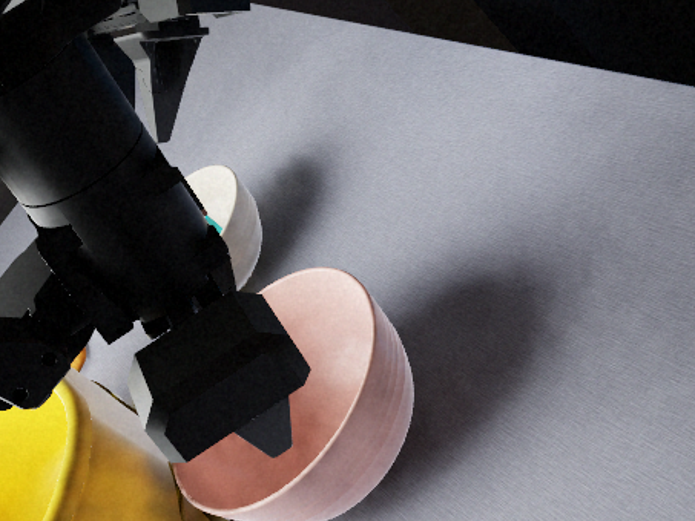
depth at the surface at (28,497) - 81.6 cm
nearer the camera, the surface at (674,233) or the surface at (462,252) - the surface at (674,233)
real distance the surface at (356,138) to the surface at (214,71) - 30.0 cm
